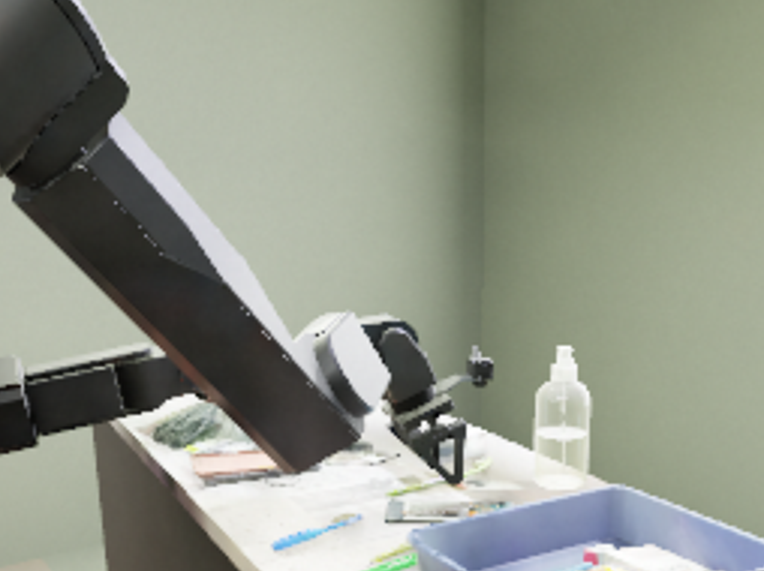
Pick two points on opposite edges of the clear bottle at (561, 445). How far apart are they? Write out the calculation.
True span: about 14.4 cm
Edge pixels: (559, 489), (564, 382)
Span in pixels = sqrt((564 - 559)^2 + (489 - 382)^2) = 107 px
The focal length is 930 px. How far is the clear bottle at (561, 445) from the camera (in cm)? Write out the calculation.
Distance = focal length * true span / span in pixels = 930 * 14.4 / 107 = 125.2 cm
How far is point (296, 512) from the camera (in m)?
1.188
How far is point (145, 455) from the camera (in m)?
1.492
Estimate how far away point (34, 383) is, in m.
1.075
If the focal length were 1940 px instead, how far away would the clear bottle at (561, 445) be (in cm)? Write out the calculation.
Distance = focal length * true span / span in pixels = 1940 * 14.4 / 107 = 261.1 cm
